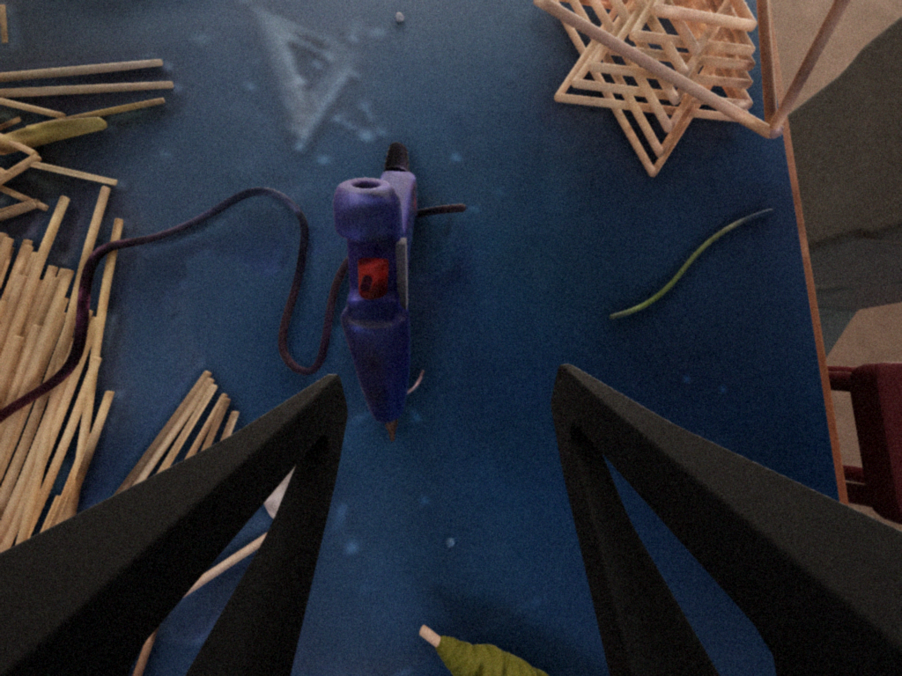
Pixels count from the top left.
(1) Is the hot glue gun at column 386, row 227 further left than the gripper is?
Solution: Yep.
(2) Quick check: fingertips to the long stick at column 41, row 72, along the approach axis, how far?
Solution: 19.3 centimetres.
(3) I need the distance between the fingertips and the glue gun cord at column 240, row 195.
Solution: 19.3 centimetres.
